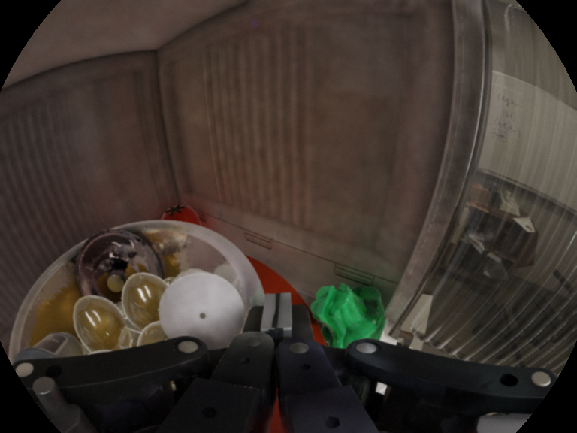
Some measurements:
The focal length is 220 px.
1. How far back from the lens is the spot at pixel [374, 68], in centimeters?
It's about 9.7 centimeters away.
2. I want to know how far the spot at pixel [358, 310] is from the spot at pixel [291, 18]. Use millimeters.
My estimate is 207 millimeters.
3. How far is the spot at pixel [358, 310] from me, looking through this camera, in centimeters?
It's 14.0 centimeters away.
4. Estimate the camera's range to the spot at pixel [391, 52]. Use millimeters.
Depth: 86 millimeters.
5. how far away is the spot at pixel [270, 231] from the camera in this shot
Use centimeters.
20.2 centimeters.
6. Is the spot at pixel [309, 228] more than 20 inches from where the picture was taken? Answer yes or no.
No
